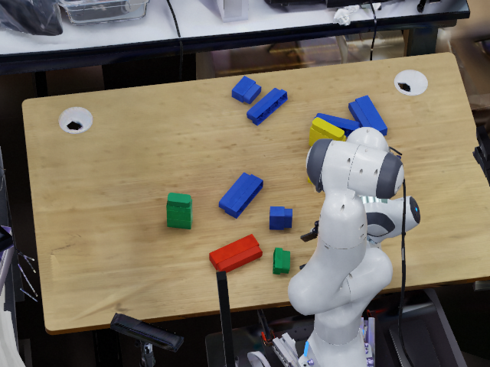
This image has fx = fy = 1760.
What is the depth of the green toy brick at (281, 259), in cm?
471.7
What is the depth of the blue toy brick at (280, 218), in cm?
451.5
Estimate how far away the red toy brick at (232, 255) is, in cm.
455.5
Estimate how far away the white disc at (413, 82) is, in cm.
489.5
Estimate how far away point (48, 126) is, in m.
4.793
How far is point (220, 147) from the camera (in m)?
4.758
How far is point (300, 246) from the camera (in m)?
4.567
